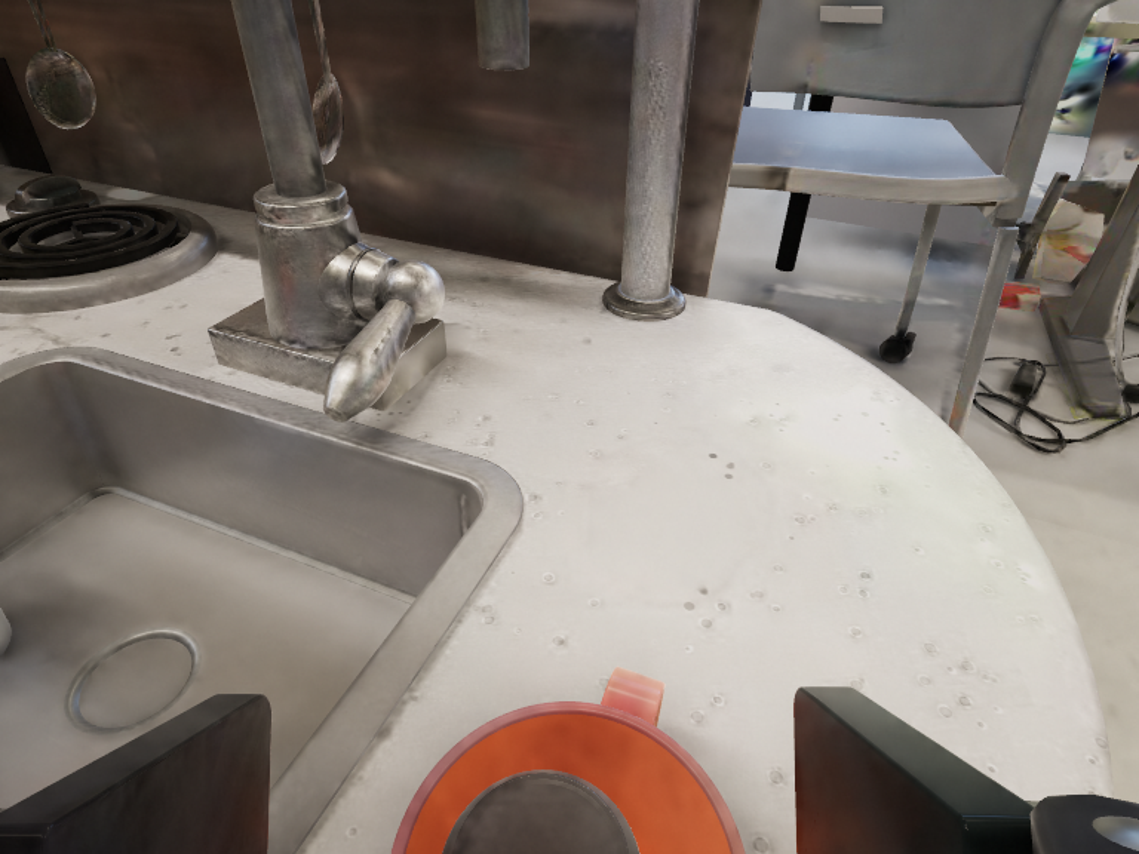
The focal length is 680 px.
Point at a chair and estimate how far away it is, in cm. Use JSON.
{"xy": [898, 154], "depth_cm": 95.9}
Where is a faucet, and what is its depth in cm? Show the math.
Position in the image: (286, 77)
Endpoints: (255, 101), (308, 91)
Size in the image = sqrt((308 - 255)^2 + (101 - 91)^2) = 54 px
Actual size: about 1.8 cm
Depth = focal length * actual size / size in the image = 680 * 1.8 / 54 = 22.7 cm
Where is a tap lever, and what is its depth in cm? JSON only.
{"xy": [381, 282], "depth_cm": 26.4}
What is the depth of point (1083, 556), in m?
0.98
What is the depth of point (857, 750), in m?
0.07
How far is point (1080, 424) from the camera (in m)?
1.25
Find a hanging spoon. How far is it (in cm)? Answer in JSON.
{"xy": [58, 104], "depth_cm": 39.5}
